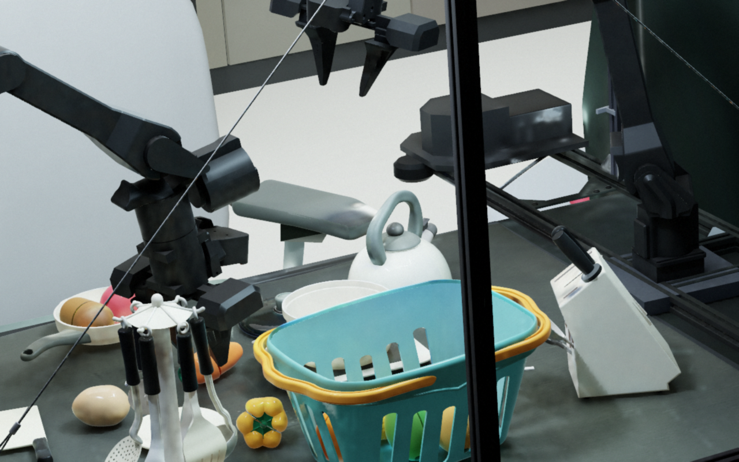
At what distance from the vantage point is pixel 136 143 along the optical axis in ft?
6.89

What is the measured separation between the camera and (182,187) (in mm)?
2158

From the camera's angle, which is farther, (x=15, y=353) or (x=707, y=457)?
(x=15, y=353)

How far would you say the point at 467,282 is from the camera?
70.46 inches

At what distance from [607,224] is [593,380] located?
0.51 meters

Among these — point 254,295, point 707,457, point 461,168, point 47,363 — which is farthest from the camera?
point 47,363

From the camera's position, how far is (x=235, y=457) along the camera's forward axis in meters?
2.09

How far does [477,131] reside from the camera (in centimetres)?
174.3

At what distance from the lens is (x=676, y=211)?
2.35m

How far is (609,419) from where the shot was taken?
2.11m

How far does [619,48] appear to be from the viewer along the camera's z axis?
2.31 metres

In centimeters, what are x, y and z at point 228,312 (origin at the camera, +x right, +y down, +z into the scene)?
(-14.3, 8.3, 213.8)

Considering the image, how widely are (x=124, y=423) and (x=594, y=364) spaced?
48.7 cm

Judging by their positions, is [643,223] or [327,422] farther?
[643,223]

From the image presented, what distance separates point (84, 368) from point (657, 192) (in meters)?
0.66

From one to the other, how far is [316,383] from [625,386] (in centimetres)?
37.4

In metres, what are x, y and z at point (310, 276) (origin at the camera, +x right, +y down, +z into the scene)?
(-0.071, 0.055, 2.527)
